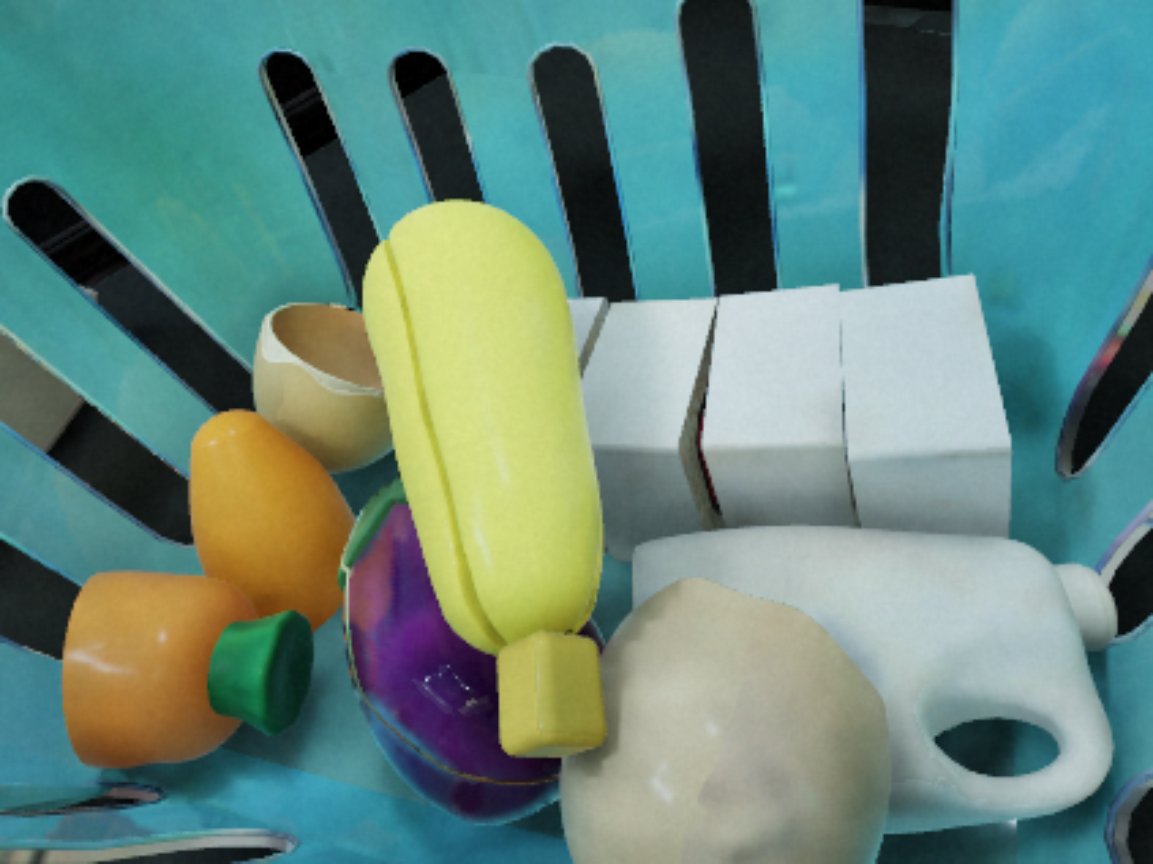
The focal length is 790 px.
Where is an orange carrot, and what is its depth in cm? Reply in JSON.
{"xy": [156, 663], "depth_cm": 13.5}
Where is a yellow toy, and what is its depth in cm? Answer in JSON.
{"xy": [472, 418], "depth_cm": 10.3}
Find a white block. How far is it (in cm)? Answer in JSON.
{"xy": [936, 445], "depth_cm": 11.0}
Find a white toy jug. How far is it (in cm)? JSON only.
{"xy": [952, 655], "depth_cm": 10.5}
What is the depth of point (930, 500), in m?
0.118
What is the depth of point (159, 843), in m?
0.121
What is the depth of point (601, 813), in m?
0.087
